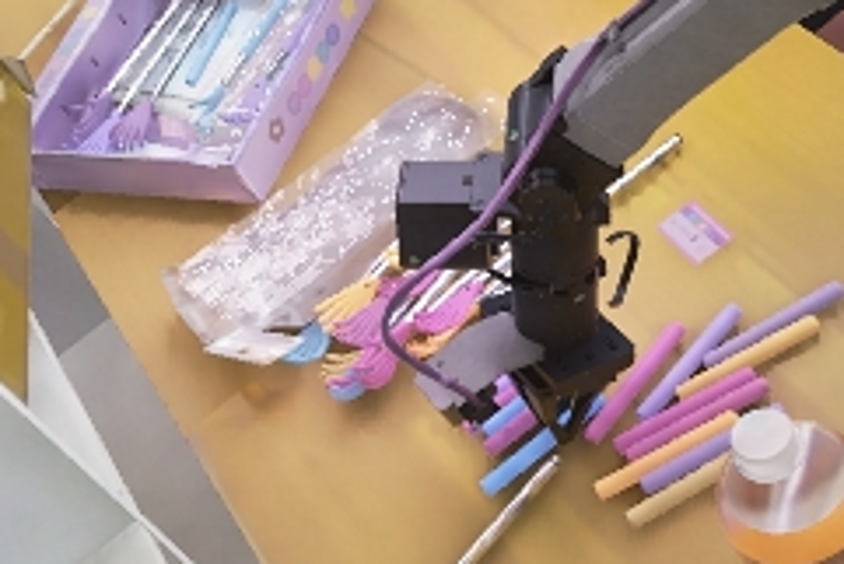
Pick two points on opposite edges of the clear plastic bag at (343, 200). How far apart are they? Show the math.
Actual size ≈ 27.0 cm
Opposite edges: (207, 304), (459, 112)
Apparent size = √((459 − 207)² + (304 − 112)²) = 317 px
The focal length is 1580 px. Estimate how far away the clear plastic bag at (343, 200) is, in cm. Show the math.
Depth = focal length × actual size ÷ apparent size = 1580 × 27.0 ÷ 317 = 134.6 cm
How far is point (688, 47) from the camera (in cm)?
85.1
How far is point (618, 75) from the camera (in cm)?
87.3
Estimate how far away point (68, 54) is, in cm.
158.8
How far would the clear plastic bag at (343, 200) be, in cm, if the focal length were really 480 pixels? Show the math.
Depth = focal length × actual size ÷ apparent size = 480 × 27.0 ÷ 317 = 40.9 cm
